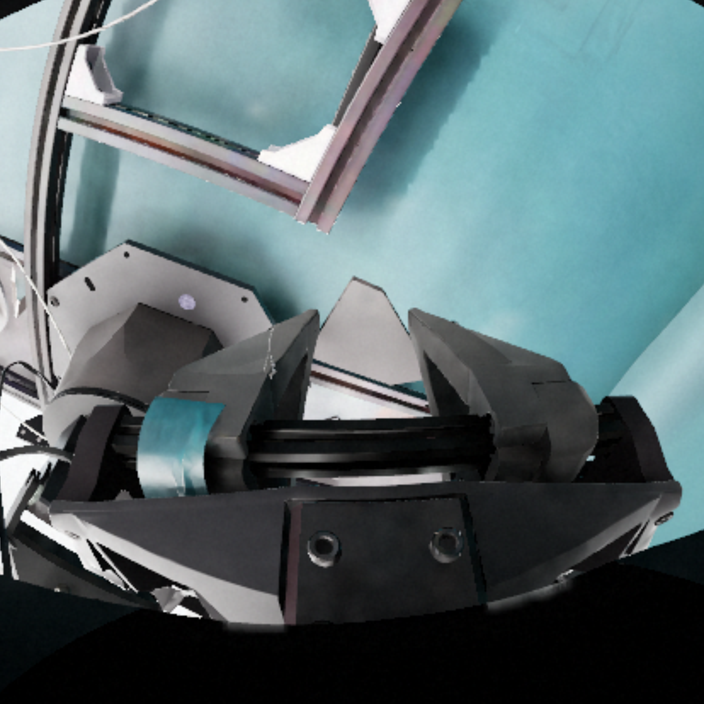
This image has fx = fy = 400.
[request] What depth would a depth sensor at the camera report for the plate at pixel (347, 330)?
[reply] 0.167 m
[request] How far is point (393, 26) from me, looking through this camera?
[reply] 0.132 m
[request] Compared with point (432, 87), is point (381, 174) closer to the camera? Answer yes or no.
[reply] no
[request] What's farther from the viewpoint: point (315, 271) or point (570, 575)?
[reply] point (315, 271)
